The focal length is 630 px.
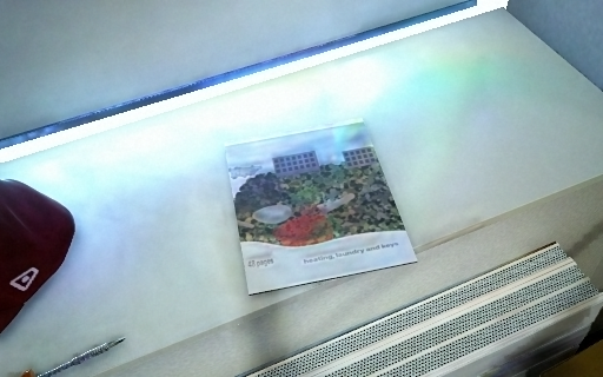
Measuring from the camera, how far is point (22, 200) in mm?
818

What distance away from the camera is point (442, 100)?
1.004m

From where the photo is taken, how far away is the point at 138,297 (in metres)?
0.792

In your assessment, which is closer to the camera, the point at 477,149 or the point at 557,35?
the point at 477,149

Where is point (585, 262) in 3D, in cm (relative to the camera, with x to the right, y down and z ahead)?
(51.2, 13.3, 112.6)

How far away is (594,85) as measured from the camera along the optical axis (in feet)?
3.304

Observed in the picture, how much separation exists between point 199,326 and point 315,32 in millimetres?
518

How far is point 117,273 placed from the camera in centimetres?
81.8

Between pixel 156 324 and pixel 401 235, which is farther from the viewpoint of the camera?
pixel 401 235

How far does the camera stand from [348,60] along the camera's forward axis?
42.73 inches

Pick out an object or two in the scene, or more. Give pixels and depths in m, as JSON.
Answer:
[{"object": "orange screwdriver", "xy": [80, 357], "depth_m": 0.721}, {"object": "printed paper", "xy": [289, 202], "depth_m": 0.877}]

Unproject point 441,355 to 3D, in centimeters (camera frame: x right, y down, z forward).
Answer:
(20.0, 23.9, 89.5)

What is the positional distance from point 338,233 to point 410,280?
14.9cm

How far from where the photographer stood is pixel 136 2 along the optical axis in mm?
867

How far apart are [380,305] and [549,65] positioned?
497 millimetres

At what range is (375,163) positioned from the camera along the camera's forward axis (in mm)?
916

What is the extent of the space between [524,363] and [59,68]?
0.834 meters

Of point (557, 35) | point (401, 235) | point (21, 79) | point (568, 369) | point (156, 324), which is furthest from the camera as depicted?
point (557, 35)
